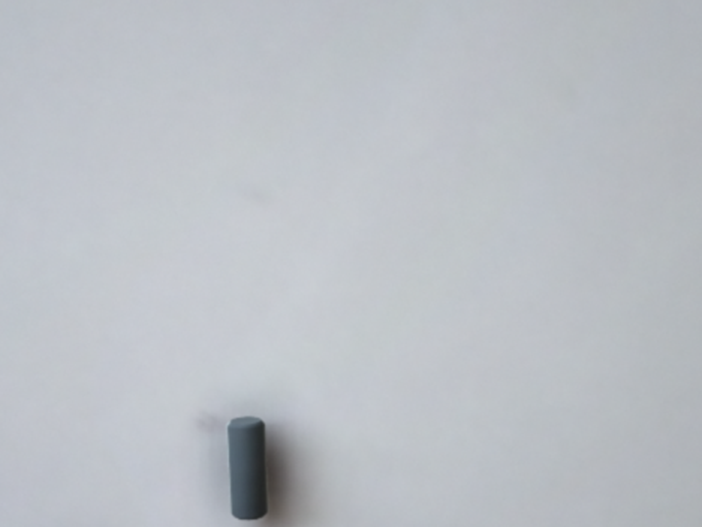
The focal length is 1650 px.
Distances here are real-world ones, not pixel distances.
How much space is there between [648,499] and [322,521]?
0.043 meters

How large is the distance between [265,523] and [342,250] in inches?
1.48

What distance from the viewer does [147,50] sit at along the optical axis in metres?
0.204

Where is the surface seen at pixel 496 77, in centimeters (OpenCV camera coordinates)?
(1.8, -2.3, 20.8)

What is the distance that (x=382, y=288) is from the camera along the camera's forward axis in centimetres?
21.1

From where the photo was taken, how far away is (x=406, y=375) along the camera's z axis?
8.41 inches

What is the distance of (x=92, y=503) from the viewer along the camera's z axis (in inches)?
8.44

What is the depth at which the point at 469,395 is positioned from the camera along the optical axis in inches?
8.44

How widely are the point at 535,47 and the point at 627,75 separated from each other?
0.012 metres

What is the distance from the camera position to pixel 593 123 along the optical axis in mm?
209

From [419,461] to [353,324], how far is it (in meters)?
0.020

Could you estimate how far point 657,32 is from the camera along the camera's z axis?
208 mm

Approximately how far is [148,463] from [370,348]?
0.033 metres

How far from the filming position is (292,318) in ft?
0.694

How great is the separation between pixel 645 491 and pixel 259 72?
7.4 cm

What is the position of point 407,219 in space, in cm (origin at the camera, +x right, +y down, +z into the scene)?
(0.7, -0.6, 21.0)

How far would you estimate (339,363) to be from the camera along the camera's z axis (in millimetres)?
213

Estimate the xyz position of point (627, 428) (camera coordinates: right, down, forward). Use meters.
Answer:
(0.036, 0.022, 0.216)
